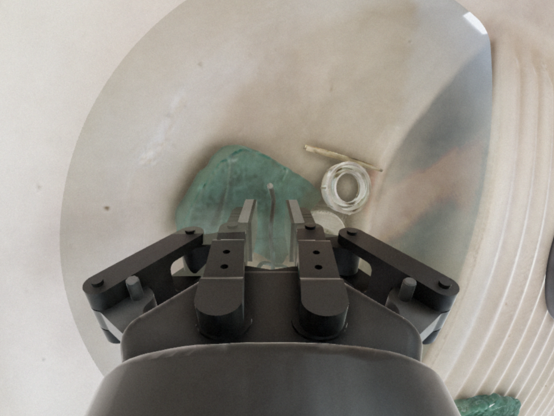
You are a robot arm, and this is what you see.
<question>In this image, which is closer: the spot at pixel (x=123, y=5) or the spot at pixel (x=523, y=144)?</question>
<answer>the spot at pixel (x=123, y=5)</answer>
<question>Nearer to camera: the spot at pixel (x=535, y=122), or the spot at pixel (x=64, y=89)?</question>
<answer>the spot at pixel (x=64, y=89)</answer>
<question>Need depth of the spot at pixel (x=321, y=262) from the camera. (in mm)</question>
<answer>81 millimetres</answer>
